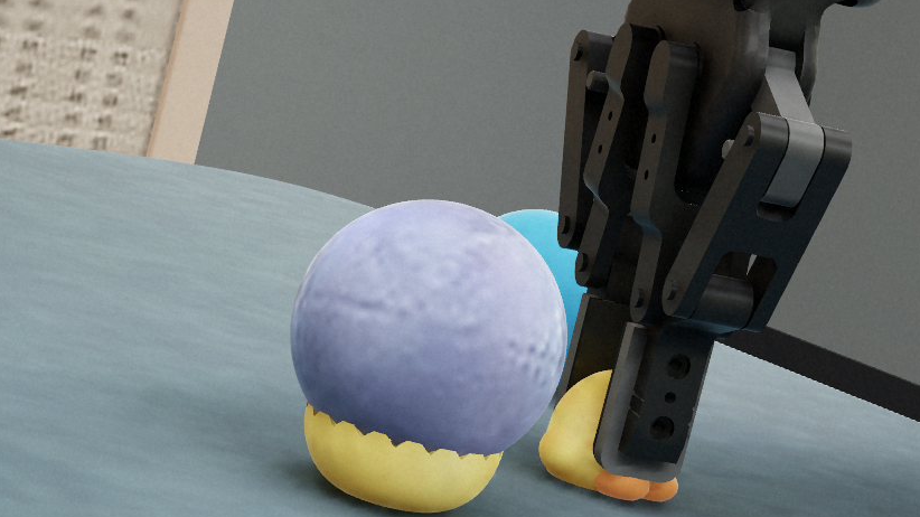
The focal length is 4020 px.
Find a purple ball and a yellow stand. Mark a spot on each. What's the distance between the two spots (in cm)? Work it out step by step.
Purple ball: pixel (409, 320), depth ≈ 89.7 cm
Yellow stand: pixel (394, 486), depth ≈ 91.1 cm
Gap across the image ≈ 3.8 cm
Depth gap = 91.1 − 89.7 = 1.4 cm
Total distance = √(gap across the image² + depth gap²) = √(3.8² + 1.4²) = 4.0 cm
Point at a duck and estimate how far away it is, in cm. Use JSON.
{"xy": [568, 448], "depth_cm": 100.0}
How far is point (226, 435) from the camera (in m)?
0.960
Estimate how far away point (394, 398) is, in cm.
90.0
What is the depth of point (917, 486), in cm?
113.3
